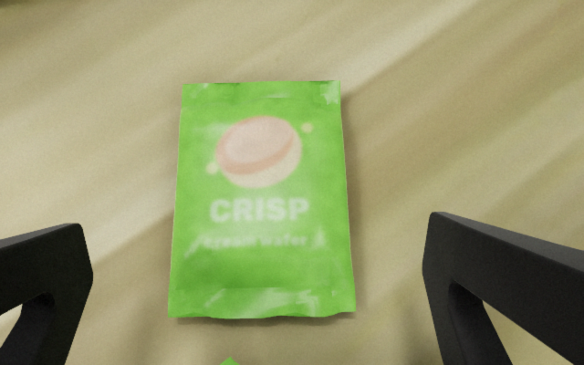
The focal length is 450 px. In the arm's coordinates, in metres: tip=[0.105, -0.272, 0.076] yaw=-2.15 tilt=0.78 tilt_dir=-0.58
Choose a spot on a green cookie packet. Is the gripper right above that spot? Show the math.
Green cookie packet: pixel (269, 183)
Where the gripper would land: (263, 268)
Error right in the picture ≈ 0.001 m
Error up in the picture ≈ 0.024 m
Picture right, in the arm's axes = (cos(yaw), sin(yaw)) = (cos(-2.15), sin(-2.15)) = (-0.547, -0.837)
Picture up, in the arm's axes = (-sin(yaw), cos(yaw)) = (0.837, -0.547)
Move = error right * picture right + error up * picture up = 0.001 * (-0.547, -0.837) + 0.024 * (0.837, -0.547) = (0.020, -0.014) m
Goal = tip + move = (0.105, -0.272) + (0.020, -0.014) = (0.125, -0.286) m
Distance to move = sqrt(0.020^2 + (-0.014)^2) = 0.024 m
Lined up (within 0.02 m)? 0.024 >= 0.02, so no
